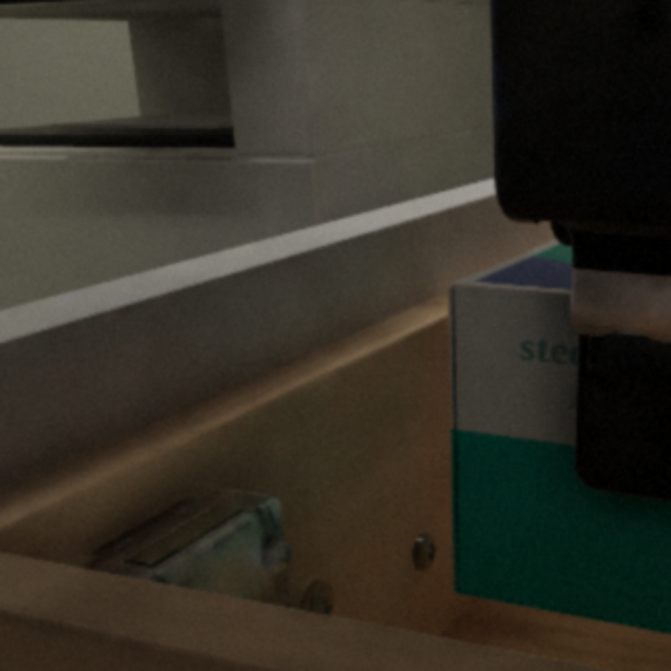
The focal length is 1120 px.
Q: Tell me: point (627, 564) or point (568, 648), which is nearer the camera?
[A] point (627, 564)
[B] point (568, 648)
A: [A]
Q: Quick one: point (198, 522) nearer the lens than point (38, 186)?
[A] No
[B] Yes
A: [B]
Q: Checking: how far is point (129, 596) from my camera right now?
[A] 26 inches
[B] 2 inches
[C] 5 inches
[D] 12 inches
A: [C]
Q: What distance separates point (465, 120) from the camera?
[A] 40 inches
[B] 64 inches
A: [B]
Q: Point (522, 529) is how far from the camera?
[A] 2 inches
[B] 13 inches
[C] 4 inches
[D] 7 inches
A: [D]
